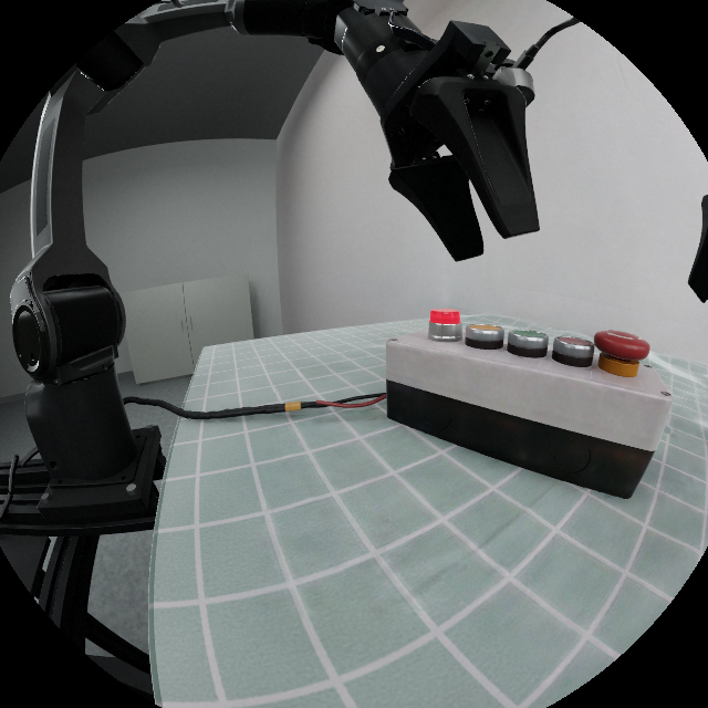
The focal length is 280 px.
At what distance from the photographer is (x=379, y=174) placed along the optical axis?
3.445 ft

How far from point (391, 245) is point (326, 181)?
2.894 ft

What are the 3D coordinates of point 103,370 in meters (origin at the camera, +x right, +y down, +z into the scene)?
(-0.192, 0.012, 0.151)

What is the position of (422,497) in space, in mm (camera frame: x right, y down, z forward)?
(35, 74, 127)

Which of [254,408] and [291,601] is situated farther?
[254,408]

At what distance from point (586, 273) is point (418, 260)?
0.608 meters

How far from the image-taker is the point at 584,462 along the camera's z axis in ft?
0.344

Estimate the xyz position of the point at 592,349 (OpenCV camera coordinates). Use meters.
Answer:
(0.133, -0.003, 0.115)

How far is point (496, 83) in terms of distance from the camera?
66mm

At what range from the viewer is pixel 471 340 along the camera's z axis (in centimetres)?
16.7

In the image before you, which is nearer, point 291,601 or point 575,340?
point 291,601

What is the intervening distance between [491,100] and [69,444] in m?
0.336

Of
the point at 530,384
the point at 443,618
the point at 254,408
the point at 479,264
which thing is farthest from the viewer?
the point at 479,264

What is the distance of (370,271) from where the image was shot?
1.281m

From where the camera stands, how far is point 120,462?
15.6cm

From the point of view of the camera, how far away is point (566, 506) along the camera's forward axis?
0.098m

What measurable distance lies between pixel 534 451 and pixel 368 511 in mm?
98

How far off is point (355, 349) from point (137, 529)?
1.214ft

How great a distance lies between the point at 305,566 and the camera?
0.089m

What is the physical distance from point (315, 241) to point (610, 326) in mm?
1857

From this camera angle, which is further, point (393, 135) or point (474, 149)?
point (393, 135)

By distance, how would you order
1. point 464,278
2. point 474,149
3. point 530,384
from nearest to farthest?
1. point 474,149
2. point 530,384
3. point 464,278

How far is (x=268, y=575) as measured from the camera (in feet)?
0.271
